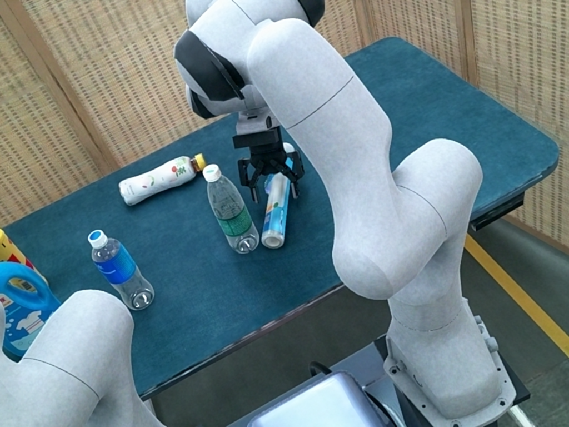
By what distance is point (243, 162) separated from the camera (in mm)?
1338

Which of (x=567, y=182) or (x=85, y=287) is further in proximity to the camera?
(x=567, y=182)

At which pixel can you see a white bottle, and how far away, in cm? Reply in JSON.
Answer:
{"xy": [141, 191], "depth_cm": 149.7}

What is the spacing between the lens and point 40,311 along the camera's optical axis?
1.236 metres

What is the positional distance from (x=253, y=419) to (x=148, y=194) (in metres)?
0.692

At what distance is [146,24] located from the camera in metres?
1.721

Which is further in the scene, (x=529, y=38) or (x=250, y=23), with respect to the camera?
(x=529, y=38)

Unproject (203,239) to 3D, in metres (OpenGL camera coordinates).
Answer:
(-0.184, -0.060, -1.379)

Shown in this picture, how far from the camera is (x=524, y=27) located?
1499 millimetres

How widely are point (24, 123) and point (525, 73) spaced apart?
1386mm

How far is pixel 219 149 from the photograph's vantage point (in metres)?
1.598

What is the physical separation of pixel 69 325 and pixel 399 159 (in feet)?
2.832

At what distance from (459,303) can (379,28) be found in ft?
4.610

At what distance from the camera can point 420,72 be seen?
1.593 m

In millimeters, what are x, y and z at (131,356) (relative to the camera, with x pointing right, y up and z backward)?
(-302, -282, -1206)

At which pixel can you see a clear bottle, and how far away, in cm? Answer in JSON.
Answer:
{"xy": [248, 238], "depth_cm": 128.0}

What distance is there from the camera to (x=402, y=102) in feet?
5.015

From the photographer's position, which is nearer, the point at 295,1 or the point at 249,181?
the point at 295,1

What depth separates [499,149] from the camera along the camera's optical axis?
4.342 ft
